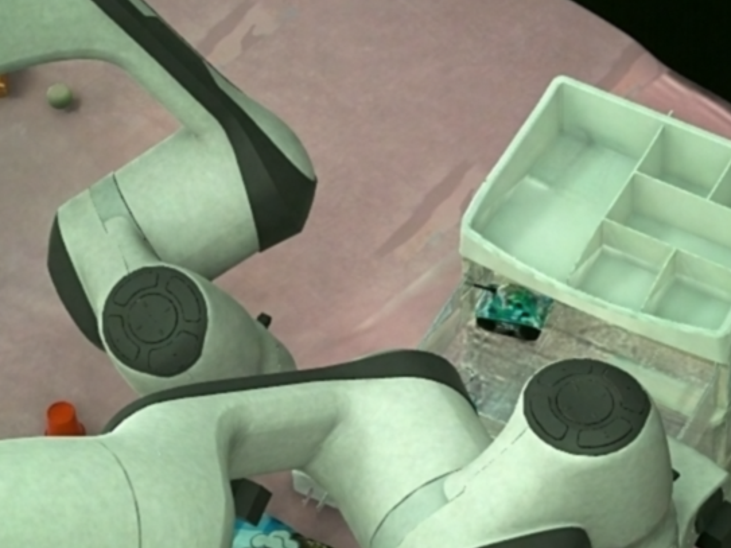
1. Camera-to-point x=203, y=170 range?
Approximately 2.20 metres.
2. What's the range from the camera to point x=30, y=278?
It's 2.68 metres away.
3. From the viewpoint of this shot, is point x=634, y=423 under 1 metre away? Yes or no?
No.
4. Tell me the distance between the camera and point x=197, y=493.
Looks like 1.75 metres.
5. Let me check the distance from point x=407, y=517 to point x=634, y=423.
About 0.14 metres, straight-line.
6. what is distance of point x=47, y=226 to the camera
Close to 2.71 metres.
7. Which one is closer to the lens, point x=723, y=257 or point x=407, y=517, in this image?
Should be point x=407, y=517.
